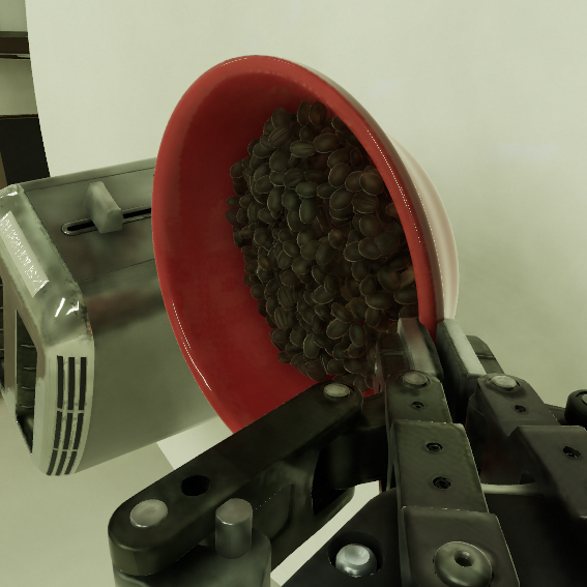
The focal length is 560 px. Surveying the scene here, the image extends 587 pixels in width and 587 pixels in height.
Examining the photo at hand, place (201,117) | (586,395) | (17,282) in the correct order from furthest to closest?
1. (17,282)
2. (201,117)
3. (586,395)

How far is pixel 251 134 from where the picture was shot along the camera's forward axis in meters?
0.242

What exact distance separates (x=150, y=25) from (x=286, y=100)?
0.364m

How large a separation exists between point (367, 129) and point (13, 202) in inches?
10.71

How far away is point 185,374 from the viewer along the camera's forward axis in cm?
39.6

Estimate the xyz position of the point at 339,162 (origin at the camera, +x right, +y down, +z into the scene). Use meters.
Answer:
(0.017, -0.048, 0.202)

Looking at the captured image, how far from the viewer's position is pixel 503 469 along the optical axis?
0.107m

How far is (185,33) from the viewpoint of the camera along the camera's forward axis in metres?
0.469

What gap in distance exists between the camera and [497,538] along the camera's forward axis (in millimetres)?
72

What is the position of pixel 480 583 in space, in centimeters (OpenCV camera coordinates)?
(2.2, 3.4, 6.5)

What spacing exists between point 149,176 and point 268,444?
0.326 meters

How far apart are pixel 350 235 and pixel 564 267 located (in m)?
0.130

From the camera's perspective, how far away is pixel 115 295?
0.325 m

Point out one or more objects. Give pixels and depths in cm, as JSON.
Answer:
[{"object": "red bowl", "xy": [217, 119], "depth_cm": 23.1}]

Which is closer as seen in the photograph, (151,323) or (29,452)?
(151,323)

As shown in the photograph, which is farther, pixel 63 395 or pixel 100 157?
pixel 100 157

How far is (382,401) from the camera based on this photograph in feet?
0.411

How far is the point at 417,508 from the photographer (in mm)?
77
